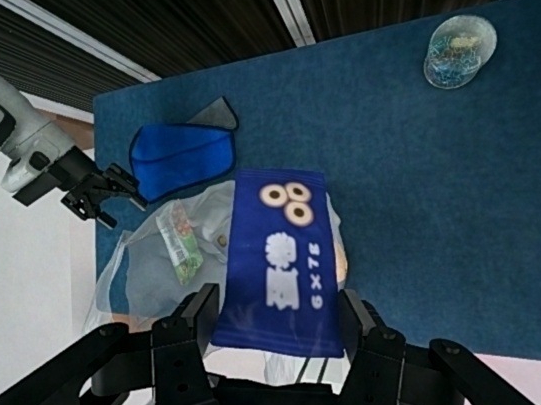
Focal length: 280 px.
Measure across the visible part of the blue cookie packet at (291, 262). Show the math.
True size ≈ 6.2 cm
Opposite edges: (228, 254), (336, 268)
Apparent size = √((336 − 228)² + (268 − 254)²) = 109 px
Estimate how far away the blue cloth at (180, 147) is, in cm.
71.5
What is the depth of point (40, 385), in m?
0.071
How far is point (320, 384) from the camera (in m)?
0.078
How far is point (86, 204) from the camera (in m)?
0.539
